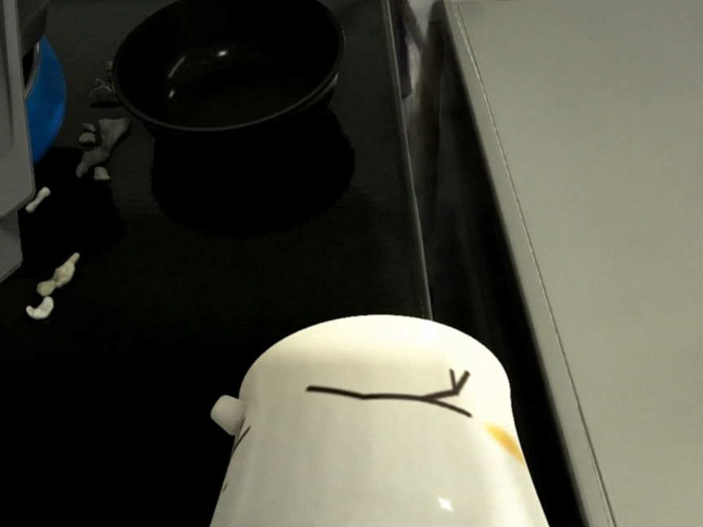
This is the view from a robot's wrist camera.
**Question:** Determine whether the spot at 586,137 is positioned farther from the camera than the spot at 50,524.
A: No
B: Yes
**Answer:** B

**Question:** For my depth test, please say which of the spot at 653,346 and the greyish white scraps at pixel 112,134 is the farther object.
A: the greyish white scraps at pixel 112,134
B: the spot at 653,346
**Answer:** A

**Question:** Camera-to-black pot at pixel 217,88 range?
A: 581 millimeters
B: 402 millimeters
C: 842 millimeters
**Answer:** A

